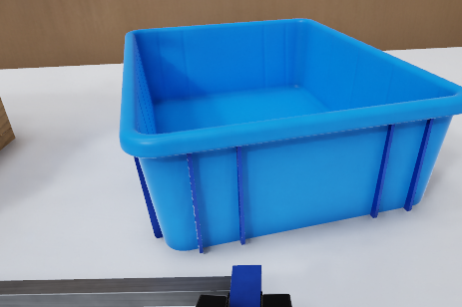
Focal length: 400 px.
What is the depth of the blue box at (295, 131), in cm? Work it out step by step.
Physical size: about 16.1 cm
Endpoints: (119, 144), (450, 121)
Size in pixels = sqrt((450 - 119)^2 + (144 - 121)^2) = 332 px
Distance = focal length * physical size / size in pixels = 400 * 16.1 / 332 = 19.4 cm
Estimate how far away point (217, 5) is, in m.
0.505
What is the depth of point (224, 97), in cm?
39.6
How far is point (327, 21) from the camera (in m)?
0.533
